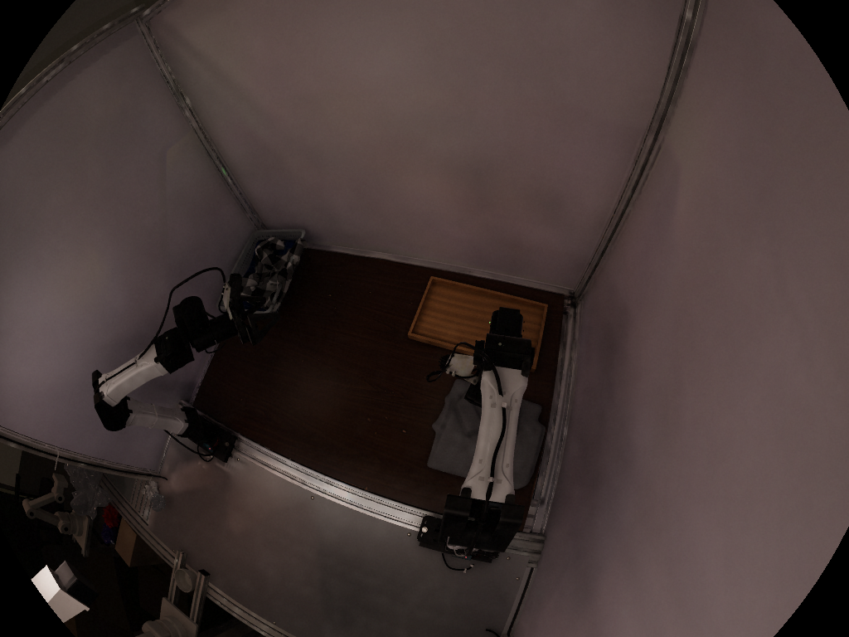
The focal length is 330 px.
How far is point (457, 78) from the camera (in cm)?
51.2
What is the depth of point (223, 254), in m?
1.027
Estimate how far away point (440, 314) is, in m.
0.963
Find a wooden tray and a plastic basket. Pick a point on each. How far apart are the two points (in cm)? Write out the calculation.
Wooden tray: pixel (448, 282), depth ≈ 99.5 cm
Plastic basket: pixel (249, 245), depth ≈ 112.6 cm
Offset in the image plane ≈ 77.8 cm
Depth offset = 112.6 - 99.5 = 13.1 cm
Total distance = √(offset in the image plane² + depth offset²) = √(77.8² + 13.1²) = 78.9 cm
